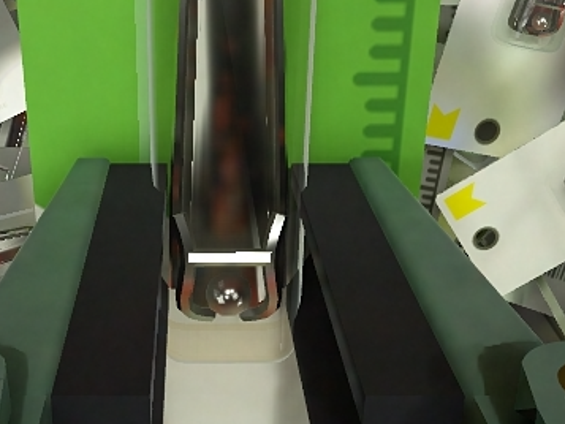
- Let me know the depth of pixel [532, 68]. A rough figure will do.
- 12 inches
- Which sits closer to the camera, pixel [337, 358] or pixel [523, 404], in this frame?
- pixel [523, 404]
- closer one? pixel [98, 22] / pixel [171, 404]
- pixel [98, 22]
- Is pixel [404, 13] less than 2.1 inches away from where the picture was taken? Answer yes or no.
- no
